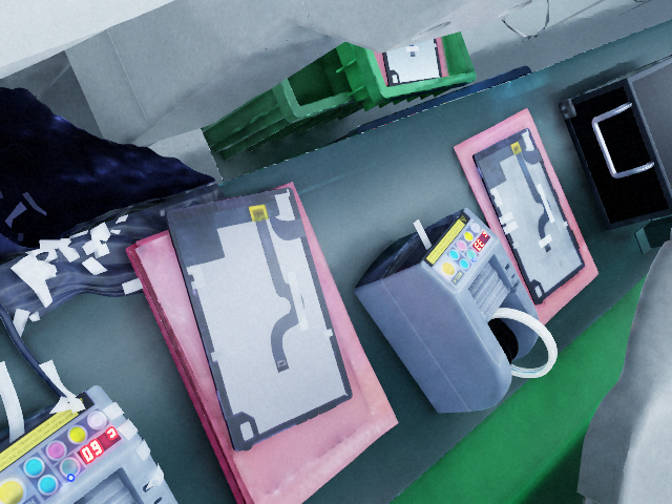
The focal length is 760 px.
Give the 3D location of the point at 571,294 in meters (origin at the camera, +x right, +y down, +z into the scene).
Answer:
(0.351, 0.063, 1.126)

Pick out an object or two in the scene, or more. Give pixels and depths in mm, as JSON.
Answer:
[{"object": "grey panel", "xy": [531, 216], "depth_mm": 1103}, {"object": "blue-grey tape dispenser", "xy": [435, 297], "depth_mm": 792}, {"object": "green tray", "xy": [374, 90], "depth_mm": 1428}]

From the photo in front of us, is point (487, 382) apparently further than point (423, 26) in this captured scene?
Yes

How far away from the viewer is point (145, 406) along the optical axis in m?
0.690

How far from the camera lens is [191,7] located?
0.706m

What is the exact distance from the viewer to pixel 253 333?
0.732 meters

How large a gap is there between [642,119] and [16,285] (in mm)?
915

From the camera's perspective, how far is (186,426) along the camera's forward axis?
28.02 inches

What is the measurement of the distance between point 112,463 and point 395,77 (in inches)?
45.57

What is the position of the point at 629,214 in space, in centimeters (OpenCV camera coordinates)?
(46.8, -5.9, 120.6)

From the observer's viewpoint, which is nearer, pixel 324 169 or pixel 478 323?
pixel 478 323

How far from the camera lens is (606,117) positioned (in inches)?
44.94

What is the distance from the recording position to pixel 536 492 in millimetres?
1012

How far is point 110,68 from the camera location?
858 millimetres

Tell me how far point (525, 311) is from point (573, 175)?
444 mm

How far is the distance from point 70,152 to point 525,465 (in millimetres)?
699

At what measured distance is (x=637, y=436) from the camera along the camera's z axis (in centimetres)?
70.8

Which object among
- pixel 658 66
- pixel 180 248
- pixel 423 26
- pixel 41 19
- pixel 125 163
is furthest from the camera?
pixel 658 66
